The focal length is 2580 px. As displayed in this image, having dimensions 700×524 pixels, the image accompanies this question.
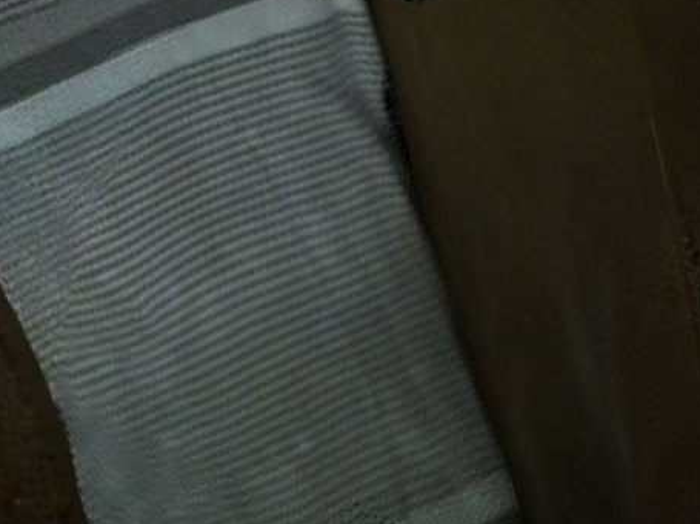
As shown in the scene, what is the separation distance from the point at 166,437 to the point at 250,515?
7.4 cm

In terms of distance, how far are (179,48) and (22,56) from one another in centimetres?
10.6

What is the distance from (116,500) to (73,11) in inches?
12.44

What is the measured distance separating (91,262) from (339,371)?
0.576ft

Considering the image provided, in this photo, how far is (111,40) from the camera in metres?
1.644

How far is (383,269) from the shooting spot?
5.345 ft

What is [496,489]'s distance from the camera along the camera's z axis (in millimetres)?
1621

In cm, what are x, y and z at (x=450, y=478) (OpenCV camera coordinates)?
(6.3, 13.6, 161.7)

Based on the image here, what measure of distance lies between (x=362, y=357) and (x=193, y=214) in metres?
0.139

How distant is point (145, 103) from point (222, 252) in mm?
107

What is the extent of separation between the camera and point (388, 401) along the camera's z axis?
1617 millimetres

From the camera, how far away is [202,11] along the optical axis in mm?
1635

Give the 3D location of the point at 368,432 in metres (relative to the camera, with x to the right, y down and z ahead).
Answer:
(0.012, 0.107, 1.614)

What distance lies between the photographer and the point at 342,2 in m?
1.640

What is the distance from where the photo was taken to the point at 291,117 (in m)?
1.628

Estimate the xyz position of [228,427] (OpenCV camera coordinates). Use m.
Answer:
(-0.077, 0.105, 1.626)

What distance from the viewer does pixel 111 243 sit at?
1.642 meters

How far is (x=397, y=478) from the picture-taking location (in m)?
1.614
